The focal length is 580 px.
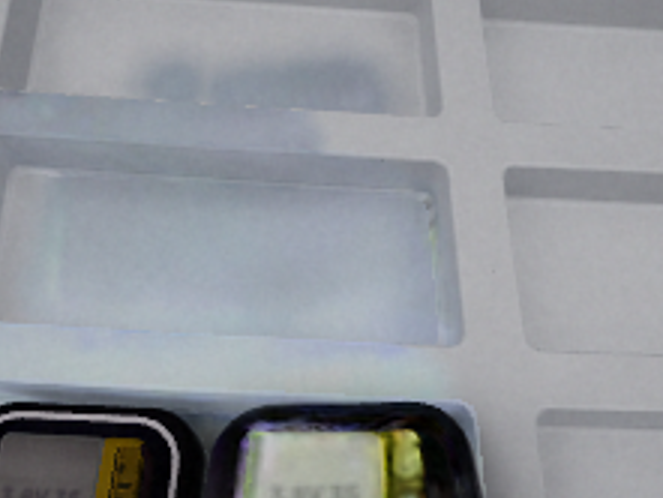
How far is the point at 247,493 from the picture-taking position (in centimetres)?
9.6

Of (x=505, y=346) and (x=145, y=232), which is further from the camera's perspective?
(x=145, y=232)

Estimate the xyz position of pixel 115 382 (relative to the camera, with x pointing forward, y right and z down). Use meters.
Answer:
(0.118, -0.045, 0.029)

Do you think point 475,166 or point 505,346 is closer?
point 505,346

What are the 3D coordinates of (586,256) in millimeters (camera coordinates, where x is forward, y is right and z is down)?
(147, 64, 3)

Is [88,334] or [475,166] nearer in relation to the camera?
[88,334]

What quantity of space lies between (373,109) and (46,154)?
87mm

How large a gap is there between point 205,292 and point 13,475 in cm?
5.7

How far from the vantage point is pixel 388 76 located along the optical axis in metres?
0.172

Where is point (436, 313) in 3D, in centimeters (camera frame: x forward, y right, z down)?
(13.9, 2.5, 1.7)

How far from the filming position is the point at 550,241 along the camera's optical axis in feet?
0.487

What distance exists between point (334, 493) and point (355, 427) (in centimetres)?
1.5

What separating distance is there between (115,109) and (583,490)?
0.469 ft

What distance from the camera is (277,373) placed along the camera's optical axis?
0.119 metres

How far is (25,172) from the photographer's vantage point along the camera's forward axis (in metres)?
0.156

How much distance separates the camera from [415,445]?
10.2 centimetres

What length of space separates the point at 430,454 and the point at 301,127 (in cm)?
8.5

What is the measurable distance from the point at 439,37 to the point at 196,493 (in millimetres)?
128

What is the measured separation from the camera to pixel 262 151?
0.145 m

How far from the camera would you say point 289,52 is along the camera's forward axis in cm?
17.6

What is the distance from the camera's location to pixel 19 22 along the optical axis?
0.169m
